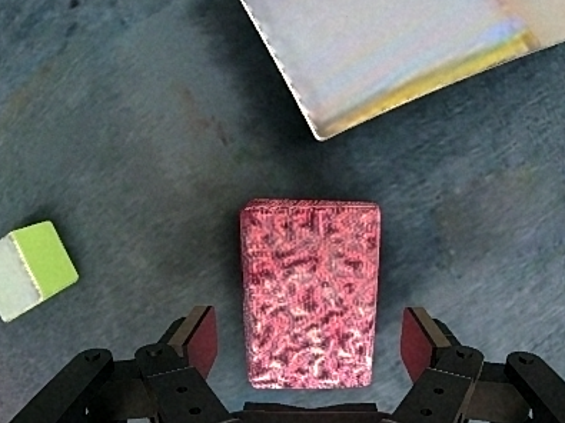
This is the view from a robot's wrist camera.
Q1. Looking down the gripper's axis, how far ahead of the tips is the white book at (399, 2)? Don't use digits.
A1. Ten millimetres

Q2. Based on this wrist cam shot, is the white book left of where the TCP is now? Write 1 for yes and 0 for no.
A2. 0

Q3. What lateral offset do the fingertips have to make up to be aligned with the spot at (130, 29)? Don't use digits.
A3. Eighty-five millimetres left

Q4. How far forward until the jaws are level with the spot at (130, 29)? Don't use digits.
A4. Thirty-three millimetres

